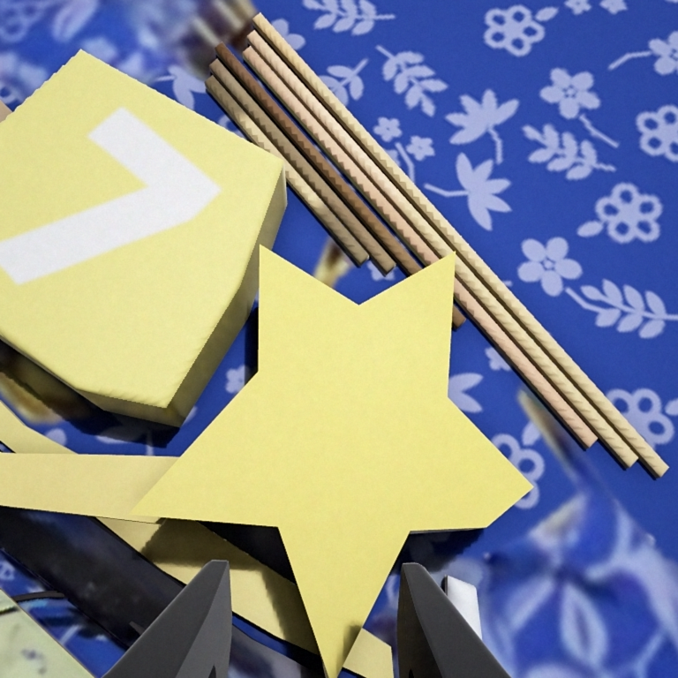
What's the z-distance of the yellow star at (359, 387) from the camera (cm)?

14.8

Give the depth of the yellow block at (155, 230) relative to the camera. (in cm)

16.6

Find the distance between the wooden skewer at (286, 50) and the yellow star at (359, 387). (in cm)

11.5

